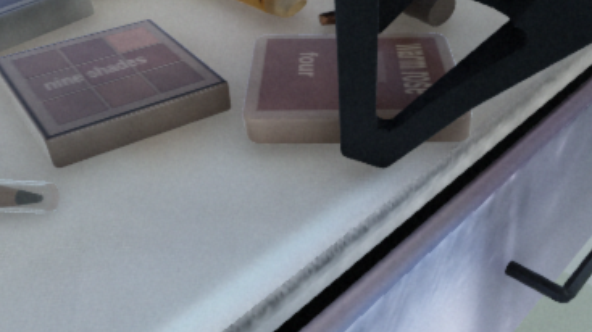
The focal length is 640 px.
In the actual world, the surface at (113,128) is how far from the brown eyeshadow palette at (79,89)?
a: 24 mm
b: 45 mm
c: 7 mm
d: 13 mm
a
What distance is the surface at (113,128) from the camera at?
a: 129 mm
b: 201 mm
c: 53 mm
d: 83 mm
b
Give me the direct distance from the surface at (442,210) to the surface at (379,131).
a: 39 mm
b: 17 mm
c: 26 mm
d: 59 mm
a
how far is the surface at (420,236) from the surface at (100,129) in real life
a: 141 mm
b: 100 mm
b
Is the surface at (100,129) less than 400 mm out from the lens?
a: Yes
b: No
a
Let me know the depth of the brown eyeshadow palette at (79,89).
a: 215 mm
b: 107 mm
a
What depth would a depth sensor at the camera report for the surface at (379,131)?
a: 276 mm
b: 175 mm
b
